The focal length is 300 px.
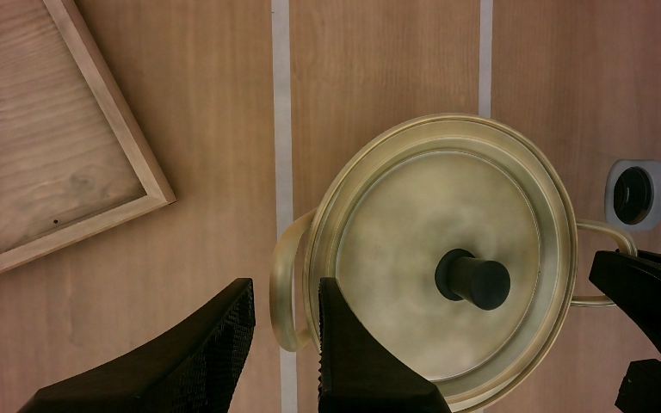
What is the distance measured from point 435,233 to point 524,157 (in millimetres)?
71

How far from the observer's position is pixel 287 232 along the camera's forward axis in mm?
129

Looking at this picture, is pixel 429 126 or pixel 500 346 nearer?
pixel 429 126

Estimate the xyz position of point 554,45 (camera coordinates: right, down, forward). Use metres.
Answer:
(0.192, -0.138, 0.259)

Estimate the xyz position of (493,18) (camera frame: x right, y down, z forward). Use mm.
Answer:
(131, -151, 243)

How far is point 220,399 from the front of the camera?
87mm

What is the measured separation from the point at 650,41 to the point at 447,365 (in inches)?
14.08

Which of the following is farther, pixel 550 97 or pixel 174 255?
pixel 550 97

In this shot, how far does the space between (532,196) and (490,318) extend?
7.6cm

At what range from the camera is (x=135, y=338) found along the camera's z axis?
0.195 metres

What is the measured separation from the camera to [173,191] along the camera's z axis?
7.68 inches

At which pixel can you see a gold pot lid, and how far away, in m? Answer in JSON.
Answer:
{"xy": [418, 236], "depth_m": 0.156}

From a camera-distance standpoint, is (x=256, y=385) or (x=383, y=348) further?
(x=256, y=385)

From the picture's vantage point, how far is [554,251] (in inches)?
7.23

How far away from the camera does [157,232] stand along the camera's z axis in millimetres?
194

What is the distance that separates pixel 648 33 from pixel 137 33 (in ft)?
1.415

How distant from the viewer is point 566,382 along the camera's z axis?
28.8 cm

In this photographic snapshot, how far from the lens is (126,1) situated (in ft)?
0.596
